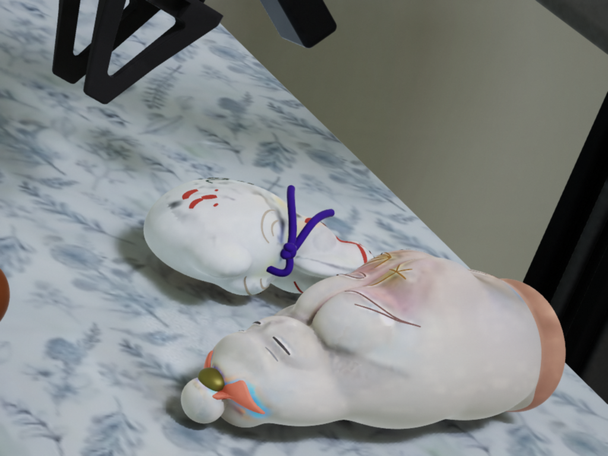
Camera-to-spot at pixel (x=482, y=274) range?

105.0 centimeters

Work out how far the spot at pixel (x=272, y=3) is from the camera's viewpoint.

107.8 centimeters

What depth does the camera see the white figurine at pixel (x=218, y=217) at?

106.6 centimeters

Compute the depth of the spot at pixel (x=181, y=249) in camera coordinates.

106.2 centimeters

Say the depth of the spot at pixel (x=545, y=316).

105.6 centimeters

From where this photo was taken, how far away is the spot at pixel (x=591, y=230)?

153.9 centimeters

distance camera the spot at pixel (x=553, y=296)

159.2 centimeters

